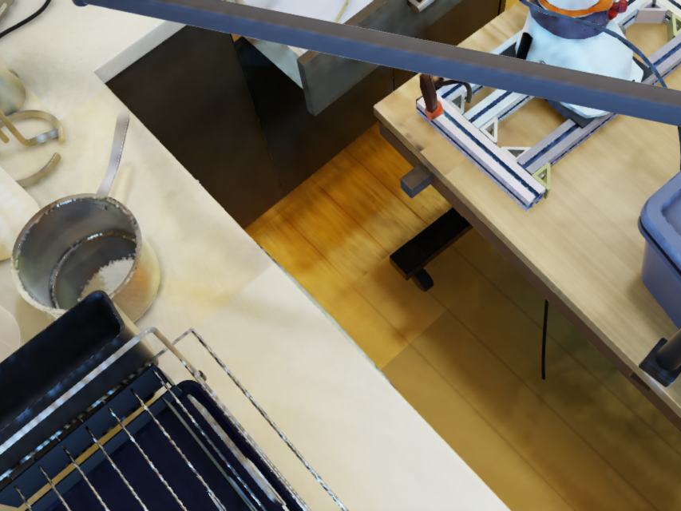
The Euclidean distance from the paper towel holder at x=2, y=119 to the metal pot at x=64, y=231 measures 20.2 centimeters.
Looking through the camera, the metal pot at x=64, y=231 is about 103.6 centimeters away.
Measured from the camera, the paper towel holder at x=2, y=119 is 108.2 centimeters away.
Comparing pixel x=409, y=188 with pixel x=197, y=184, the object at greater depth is pixel x=409, y=188.
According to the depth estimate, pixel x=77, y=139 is 115.6 centimeters from the camera.
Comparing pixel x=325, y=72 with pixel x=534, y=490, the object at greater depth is pixel x=534, y=490.
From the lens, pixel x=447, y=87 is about 131.0 centimeters away.
